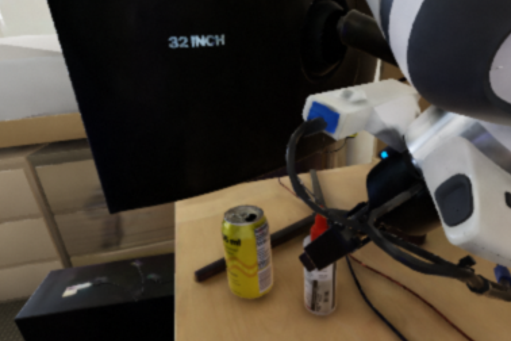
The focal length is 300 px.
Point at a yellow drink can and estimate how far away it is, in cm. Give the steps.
Position in the image: (254, 271)
Edges: (241, 205), (255, 297)
Span in pixels = sqrt((255 - 241)**2 + (297 - 205)**2) = 93 px
Real span ~ 12.9 cm
Distance from the camera = focal length * real span / span in pixels = 300 * 12.9 / 93 = 41.6 cm
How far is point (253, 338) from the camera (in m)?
0.371
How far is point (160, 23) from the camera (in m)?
0.346
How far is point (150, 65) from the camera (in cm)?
36.1
